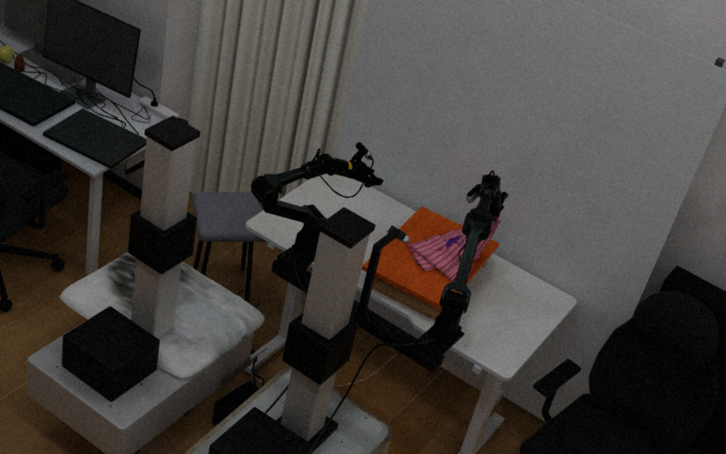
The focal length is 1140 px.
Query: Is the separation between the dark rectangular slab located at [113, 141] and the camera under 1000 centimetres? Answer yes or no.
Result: yes
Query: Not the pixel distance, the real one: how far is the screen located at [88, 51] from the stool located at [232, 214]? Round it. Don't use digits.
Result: ninety-nine centimetres
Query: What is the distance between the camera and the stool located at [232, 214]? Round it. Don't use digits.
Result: five hundred eight centimetres
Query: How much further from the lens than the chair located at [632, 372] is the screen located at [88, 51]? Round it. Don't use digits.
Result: seventy-two centimetres
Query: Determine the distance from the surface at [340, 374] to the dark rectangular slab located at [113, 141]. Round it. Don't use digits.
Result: one hundred forty-three centimetres
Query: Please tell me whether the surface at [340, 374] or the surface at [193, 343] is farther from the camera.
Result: the surface at [340, 374]
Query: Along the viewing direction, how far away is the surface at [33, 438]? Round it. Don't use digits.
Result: four hundred forty-four centimetres
